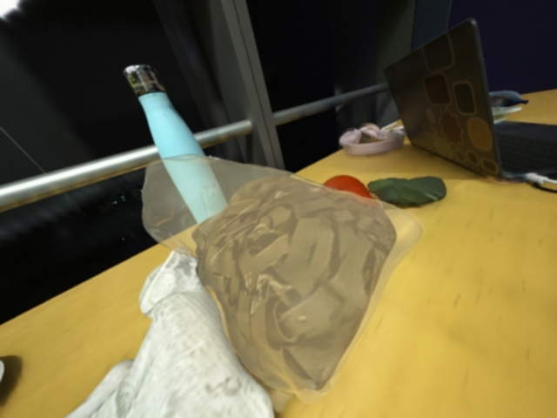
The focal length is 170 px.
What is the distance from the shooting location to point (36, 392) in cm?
15.4

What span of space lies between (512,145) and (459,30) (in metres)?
0.263

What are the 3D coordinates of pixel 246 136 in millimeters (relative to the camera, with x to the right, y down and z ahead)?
(-102, -234, 531)

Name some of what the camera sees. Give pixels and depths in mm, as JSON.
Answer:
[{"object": "light blue bottle", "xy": [168, 141], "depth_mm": 244}, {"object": "laptop", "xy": [447, 70], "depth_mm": 230}]

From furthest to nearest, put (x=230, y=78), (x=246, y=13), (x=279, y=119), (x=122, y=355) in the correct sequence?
(x=279, y=119) > (x=230, y=78) > (x=246, y=13) > (x=122, y=355)

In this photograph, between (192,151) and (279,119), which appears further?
(279,119)

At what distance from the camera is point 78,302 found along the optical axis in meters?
0.247

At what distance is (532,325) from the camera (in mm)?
113

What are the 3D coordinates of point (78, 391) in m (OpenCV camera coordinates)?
(-0.177, 0.161, 0.146)

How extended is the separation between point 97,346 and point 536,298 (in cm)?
40.2

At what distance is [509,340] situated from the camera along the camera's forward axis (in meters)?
0.110

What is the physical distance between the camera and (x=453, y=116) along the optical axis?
0.859ft

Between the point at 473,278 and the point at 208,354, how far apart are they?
22.1cm

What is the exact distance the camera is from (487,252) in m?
0.163

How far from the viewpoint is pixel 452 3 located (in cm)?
70.3

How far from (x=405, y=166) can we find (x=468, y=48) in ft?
0.696

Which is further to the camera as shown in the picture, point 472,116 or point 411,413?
point 472,116

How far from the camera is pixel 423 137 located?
15.32 inches
